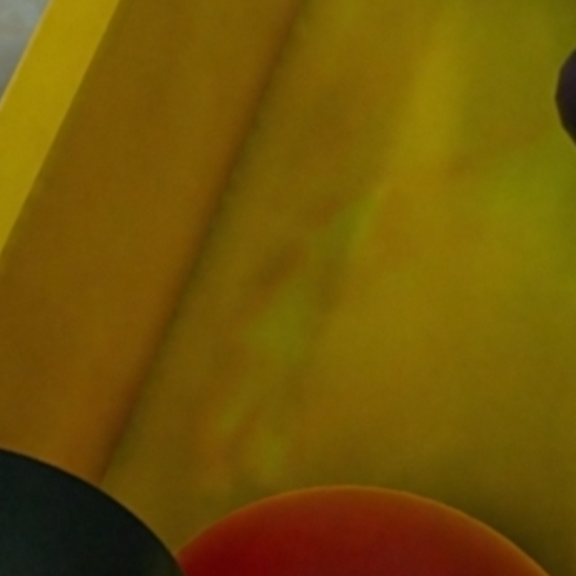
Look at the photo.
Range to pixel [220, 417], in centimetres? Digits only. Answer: 21.7
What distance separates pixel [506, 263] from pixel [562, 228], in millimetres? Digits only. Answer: 14
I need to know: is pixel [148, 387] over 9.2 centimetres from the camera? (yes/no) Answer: yes
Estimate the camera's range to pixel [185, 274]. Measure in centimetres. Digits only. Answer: 22.0
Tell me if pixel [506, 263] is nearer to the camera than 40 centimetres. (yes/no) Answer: yes
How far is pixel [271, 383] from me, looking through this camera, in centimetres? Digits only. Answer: 21.8
